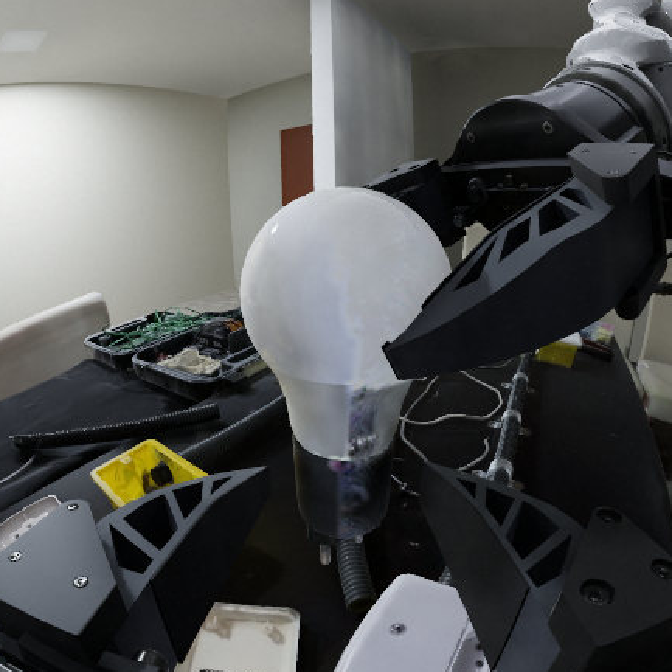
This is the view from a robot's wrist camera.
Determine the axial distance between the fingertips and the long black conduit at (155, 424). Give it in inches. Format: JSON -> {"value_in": 10.0}
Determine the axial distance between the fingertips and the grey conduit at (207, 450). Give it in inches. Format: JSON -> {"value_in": 8.2}
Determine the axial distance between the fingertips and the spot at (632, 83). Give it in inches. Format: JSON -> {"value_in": 0.6}
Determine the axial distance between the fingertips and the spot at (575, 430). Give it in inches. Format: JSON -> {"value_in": 10.2}
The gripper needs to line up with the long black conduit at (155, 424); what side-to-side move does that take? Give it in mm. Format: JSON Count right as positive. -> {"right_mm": -210}
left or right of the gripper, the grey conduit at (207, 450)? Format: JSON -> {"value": "left"}
